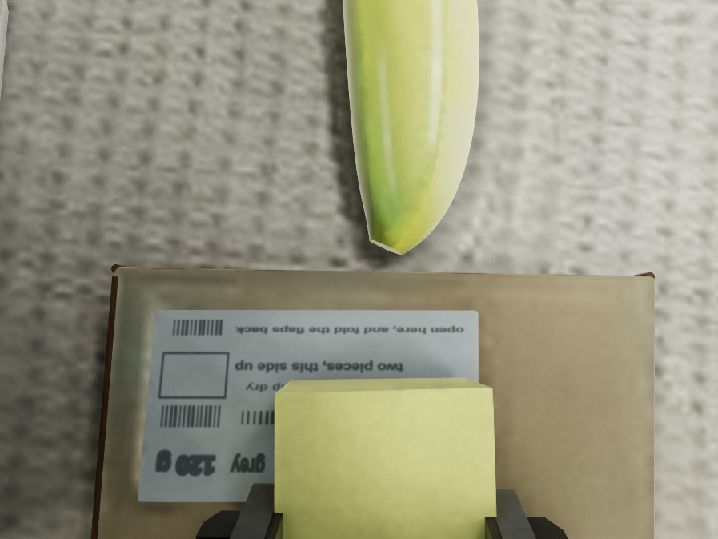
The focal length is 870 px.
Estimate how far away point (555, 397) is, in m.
0.18
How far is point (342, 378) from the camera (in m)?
0.18
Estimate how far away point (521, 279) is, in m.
0.18
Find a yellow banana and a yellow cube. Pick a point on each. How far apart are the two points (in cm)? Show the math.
Yellow banana: pixel (413, 162), depth ≈ 21.8 cm
Yellow cube: pixel (383, 525), depth ≈ 13.6 cm
Offset in the image plane ≈ 6.4 cm
Depth offset = 21.8 − 13.6 = 8.2 cm
Total distance = √(offset in the image plane² + depth offset²) = √(6.4² + 8.2²) = 10.4 cm
